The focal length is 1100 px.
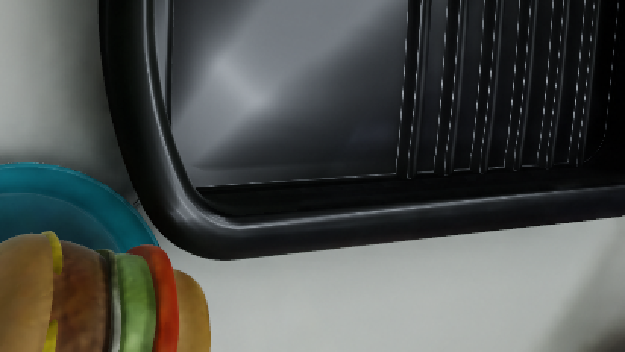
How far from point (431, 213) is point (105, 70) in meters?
0.12

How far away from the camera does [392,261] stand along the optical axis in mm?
400

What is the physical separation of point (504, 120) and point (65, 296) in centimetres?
20.8

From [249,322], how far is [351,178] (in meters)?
0.06

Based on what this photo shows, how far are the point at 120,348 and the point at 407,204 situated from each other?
0.410ft

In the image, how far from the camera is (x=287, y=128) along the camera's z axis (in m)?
0.36

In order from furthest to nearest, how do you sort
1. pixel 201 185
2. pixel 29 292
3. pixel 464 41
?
pixel 464 41
pixel 201 185
pixel 29 292

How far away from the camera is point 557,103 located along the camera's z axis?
429mm

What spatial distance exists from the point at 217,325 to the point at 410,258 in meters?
0.08

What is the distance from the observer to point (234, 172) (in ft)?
1.16

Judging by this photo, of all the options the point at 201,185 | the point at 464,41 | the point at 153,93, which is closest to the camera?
the point at 153,93

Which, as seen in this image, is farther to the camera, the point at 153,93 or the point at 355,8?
the point at 355,8

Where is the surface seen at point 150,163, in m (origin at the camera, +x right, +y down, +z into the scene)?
(-0.045, -0.004, 0.304)

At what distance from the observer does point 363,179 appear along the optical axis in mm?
383

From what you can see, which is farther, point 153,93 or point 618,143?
point 618,143

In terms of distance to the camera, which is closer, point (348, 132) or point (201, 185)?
point (201, 185)

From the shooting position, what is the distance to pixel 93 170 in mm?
327

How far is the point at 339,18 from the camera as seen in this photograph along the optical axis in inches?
14.43

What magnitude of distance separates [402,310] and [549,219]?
2.47 inches

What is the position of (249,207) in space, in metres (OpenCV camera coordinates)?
(-0.019, 0.009, 0.329)

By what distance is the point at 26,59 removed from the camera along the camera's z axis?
0.31 m

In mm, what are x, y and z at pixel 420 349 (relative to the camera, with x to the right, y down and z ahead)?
(41, 66, 415)

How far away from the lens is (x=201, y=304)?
0.28m
